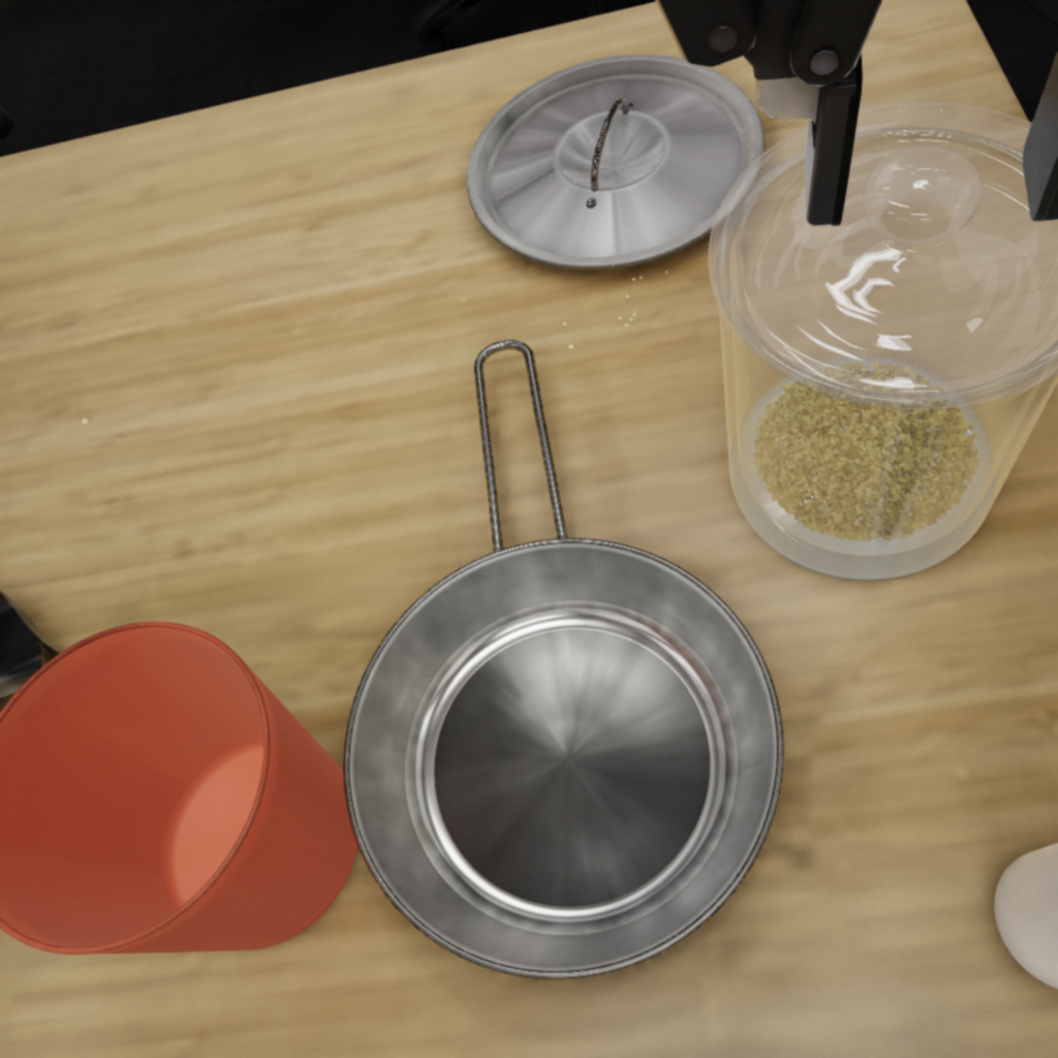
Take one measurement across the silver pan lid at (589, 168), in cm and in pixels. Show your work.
Actual size ≈ 12.1 cm
Edges: (469, 198), (763, 125)
Apparent size = √((763 - 469)² + (198 - 125)²) = 303 px
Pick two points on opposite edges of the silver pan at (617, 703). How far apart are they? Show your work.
Actual size ≈ 11.6 cm
Edges: (400, 617), (784, 755)
Apparent size = √((784 - 400)² + (755 - 617)²) = 408 px
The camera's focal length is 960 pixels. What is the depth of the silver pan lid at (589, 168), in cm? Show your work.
Depth = focal length · actual size / apparent size = 960 · 12.1 / 303 = 38.3 cm
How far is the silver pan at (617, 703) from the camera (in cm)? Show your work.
Depth = focal length · actual size / apparent size = 960 · 11.6 / 408 = 27.3 cm
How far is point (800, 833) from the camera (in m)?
0.261
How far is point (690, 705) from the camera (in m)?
0.283
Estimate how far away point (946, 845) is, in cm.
25.3
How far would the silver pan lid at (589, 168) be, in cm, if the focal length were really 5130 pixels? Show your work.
Depth = focal length · actual size / apparent size = 5130 · 12.1 / 303 = 204.9 cm
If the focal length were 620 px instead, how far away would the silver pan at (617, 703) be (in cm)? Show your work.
Depth = focal length · actual size / apparent size = 620 · 11.6 / 408 = 17.6 cm
